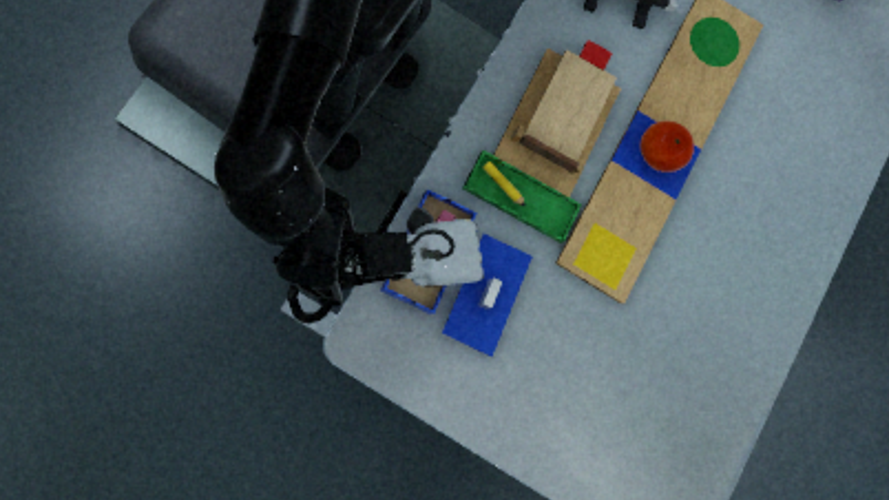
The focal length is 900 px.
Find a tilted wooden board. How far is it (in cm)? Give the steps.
Position in the image: (545, 122)
Edge pixels: (512, 216), (598, 44)
Apparent span = sqrt((598 - 512)^2 + (216 - 44)^2) = 192 px
True span ≈ 28.2 cm
Distance from the camera = focal length * true span / apparent span = 900 * 28.2 / 192 = 132.2 cm
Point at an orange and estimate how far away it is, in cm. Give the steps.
Position in the image: (677, 149)
Edge pixels: (643, 158), (690, 135)
Apparent span = sqrt((690 - 643)^2 + (158 - 135)^2) = 52 px
True span ≈ 7.1 cm
Distance from the camera = focal length * true span / apparent span = 900 * 7.1 / 52 = 122.9 cm
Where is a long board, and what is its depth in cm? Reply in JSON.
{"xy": [598, 253], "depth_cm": 127.8}
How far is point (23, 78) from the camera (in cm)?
192.9
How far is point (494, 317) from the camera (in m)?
1.24
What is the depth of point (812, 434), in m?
1.98
